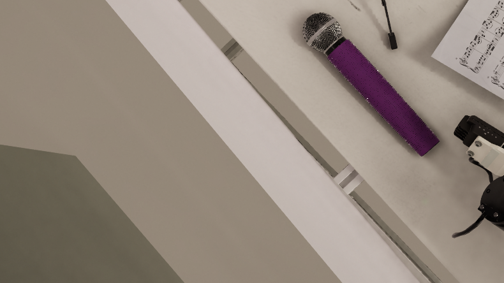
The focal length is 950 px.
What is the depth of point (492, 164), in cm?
113.6
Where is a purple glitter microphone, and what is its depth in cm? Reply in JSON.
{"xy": [344, 60], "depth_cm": 126.8}
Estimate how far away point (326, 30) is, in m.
1.272
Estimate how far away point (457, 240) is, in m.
1.250
